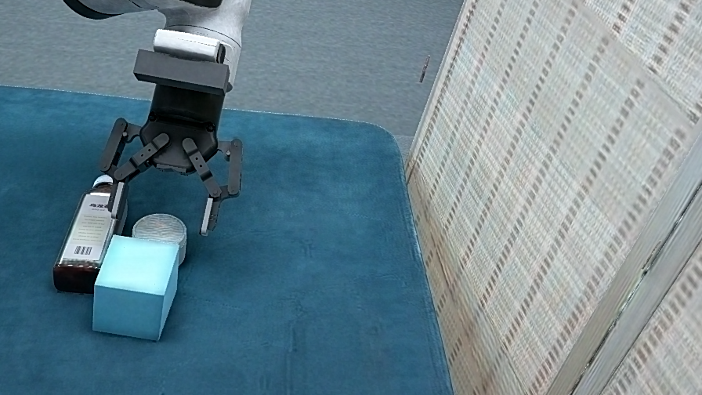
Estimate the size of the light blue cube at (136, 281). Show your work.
Real size ≈ 9.7 cm
Endpoints: (127, 336), (143, 239)
Size in the image = sqrt((143 - 127)^2 + (336 - 239)^2) = 98 px
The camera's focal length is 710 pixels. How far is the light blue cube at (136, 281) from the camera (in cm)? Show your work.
Distance from the camera = focal length * real size / size in the image = 710 * 9.7 / 98 = 70.3 cm
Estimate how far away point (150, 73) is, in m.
0.692
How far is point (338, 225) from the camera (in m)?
0.907
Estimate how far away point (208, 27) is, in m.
0.745
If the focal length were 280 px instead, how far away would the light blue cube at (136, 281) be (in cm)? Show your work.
Distance from the camera = focal length * real size / size in the image = 280 * 9.7 / 98 = 27.7 cm
